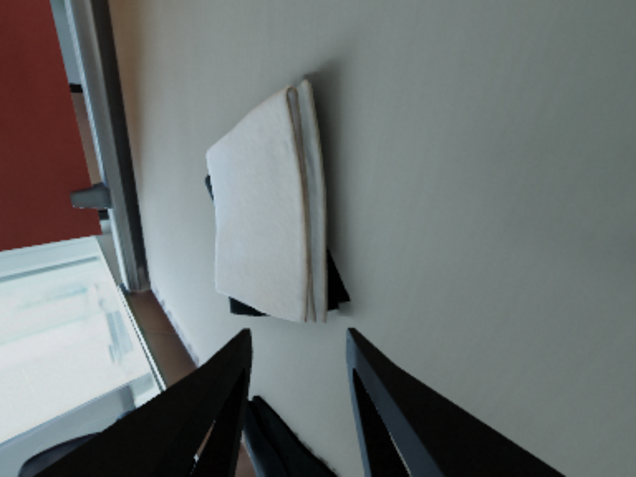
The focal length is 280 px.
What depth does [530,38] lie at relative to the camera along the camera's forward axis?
108 mm

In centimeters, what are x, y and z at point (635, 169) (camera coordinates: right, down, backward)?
(10.1, -2.2, -9.9)

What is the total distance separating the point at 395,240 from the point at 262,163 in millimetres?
110

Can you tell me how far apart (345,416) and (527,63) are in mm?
256

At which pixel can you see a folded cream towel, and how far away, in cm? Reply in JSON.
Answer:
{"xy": [262, 184], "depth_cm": 21.0}

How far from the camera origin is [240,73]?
0.23 m

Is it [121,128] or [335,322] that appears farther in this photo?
[121,128]

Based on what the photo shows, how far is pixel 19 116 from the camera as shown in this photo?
0.47m

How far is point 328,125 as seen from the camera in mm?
181

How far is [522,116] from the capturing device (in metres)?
0.12

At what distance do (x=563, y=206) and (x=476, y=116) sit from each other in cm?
4.8

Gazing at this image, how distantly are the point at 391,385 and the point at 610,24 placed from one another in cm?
12.9

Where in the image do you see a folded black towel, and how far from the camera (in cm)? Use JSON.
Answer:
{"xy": [335, 287], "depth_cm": 20.8}

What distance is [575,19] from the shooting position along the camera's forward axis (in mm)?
100

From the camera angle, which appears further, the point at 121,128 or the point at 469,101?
the point at 121,128

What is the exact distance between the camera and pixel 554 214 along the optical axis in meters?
0.12

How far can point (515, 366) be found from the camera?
0.14 metres

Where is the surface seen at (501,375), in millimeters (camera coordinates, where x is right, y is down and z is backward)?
(87, 66, -143)

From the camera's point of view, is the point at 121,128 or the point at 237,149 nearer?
the point at 237,149
